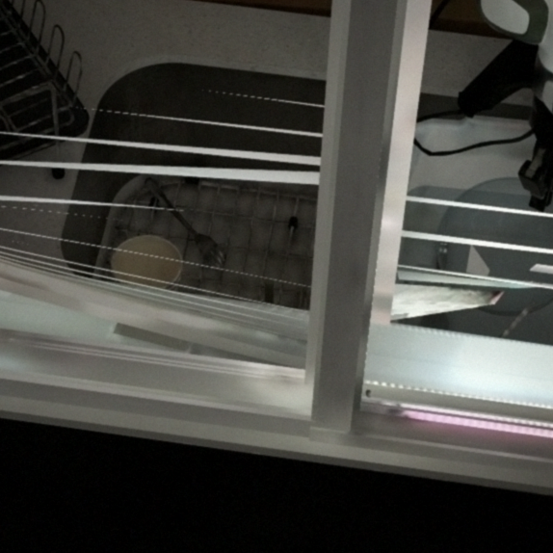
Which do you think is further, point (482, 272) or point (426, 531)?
point (482, 272)

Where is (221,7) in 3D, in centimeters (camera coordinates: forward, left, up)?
(246.2, 7.3, 35.4)

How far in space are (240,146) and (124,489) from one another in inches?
28.42

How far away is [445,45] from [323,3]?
13.26 inches

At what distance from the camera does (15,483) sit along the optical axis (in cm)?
195.7

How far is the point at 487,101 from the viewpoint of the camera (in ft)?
7.158

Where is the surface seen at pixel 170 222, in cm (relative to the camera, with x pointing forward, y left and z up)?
(251.2, 14.3, 7.3)

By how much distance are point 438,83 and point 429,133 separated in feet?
0.213

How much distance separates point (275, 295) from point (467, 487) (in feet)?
2.274

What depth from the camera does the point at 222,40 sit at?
2.424 meters

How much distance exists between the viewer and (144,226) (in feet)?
8.312

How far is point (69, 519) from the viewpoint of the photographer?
6.563 feet

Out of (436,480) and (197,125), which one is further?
(197,125)

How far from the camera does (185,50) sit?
2412mm

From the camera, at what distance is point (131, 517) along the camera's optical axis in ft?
6.489

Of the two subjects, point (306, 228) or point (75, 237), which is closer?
point (75, 237)

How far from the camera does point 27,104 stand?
2265 mm
